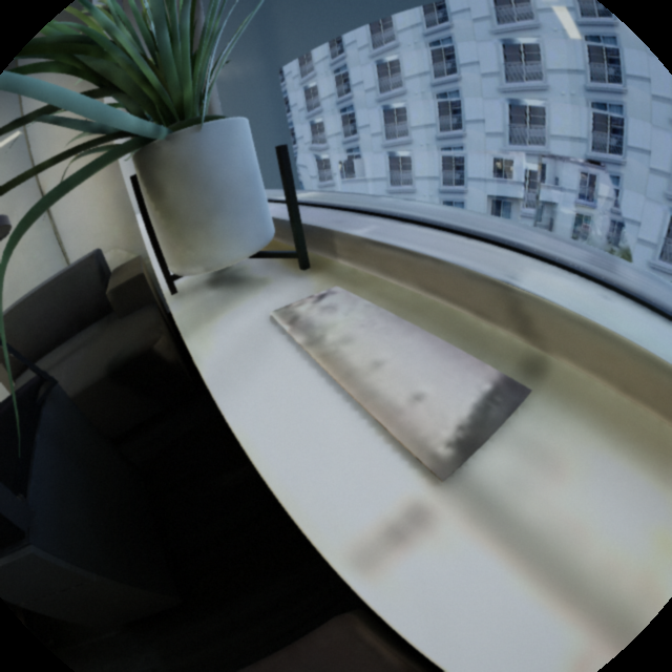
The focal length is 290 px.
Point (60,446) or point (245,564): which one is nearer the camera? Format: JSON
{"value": "point (60,446)"}
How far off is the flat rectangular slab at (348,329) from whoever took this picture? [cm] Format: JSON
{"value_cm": 15.7}
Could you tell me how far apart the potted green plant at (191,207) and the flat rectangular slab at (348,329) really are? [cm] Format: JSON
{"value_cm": 13.3}
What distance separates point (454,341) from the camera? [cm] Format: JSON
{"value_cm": 13.9}
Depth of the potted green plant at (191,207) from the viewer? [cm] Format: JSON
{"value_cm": 16.7}
